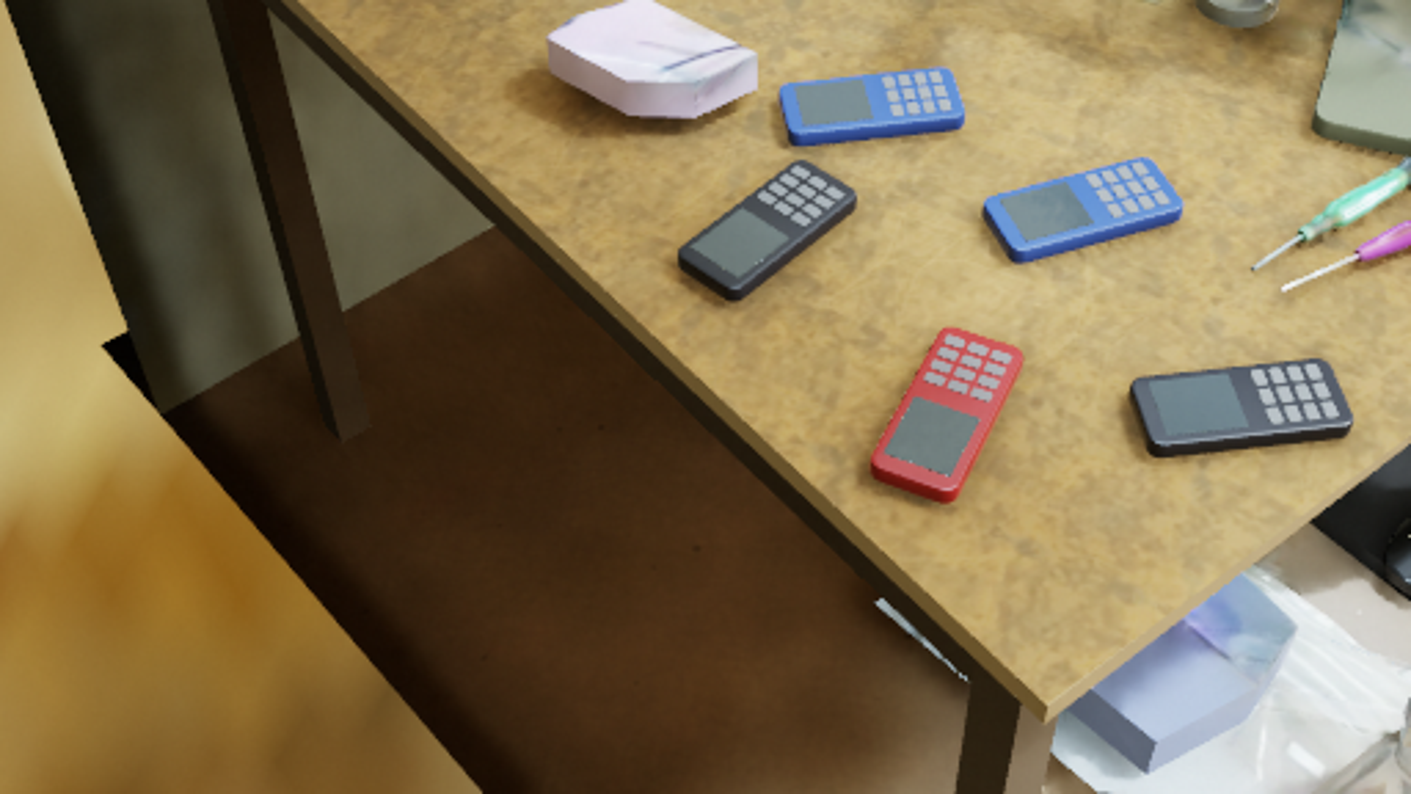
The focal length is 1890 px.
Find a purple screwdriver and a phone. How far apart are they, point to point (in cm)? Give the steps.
Purple screwdriver: at (1401, 232), depth ≈ 108.5 cm
Phone: at (1109, 216), depth ≈ 110.4 cm
Difference in the image plane ≈ 16.4 cm
Depth difference = 110.4 - 108.5 = 1.9 cm
Total distance = √(difference in the image plane² + depth difference²) = √(16.4² + 1.9²) = 16.5 cm
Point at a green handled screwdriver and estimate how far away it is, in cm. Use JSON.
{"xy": [1337, 219], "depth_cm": 109.9}
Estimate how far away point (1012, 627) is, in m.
0.94
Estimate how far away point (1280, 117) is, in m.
1.18
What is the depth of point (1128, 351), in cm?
105.3
